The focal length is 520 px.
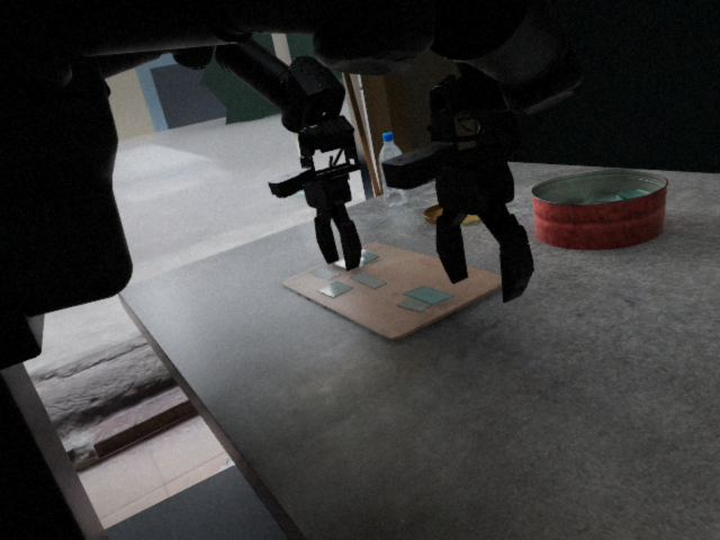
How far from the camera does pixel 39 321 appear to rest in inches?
26.58

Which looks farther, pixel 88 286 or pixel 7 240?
pixel 88 286

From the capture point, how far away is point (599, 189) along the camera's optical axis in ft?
3.483

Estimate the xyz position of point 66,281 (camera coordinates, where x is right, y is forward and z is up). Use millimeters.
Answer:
(-335, 599, -13)

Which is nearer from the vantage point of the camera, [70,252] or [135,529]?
[70,252]

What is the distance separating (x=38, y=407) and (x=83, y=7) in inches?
23.83

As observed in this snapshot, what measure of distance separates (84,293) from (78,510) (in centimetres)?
33.7

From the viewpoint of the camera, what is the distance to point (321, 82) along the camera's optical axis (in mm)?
905

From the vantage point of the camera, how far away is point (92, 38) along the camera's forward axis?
0.349 meters

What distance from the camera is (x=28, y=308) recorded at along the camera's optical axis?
0.594 meters

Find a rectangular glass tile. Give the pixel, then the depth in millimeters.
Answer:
(433, 295), 824 millimeters

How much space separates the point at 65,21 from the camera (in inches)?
13.43

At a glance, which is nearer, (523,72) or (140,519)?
(523,72)

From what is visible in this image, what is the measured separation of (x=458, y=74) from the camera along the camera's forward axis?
2.322 meters

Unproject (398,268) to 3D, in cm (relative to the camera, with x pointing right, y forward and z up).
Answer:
(7.2, 97.1, 0.3)

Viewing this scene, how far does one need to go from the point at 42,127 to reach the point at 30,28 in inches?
7.75

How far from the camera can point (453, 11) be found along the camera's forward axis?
0.361 meters

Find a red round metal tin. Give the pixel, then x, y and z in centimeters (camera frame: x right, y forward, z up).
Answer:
(641, 227), at (47.2, 87.8, 7.1)

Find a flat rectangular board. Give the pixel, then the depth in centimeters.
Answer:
(408, 275), 93.2 centimeters

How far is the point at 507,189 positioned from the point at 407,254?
42.0cm
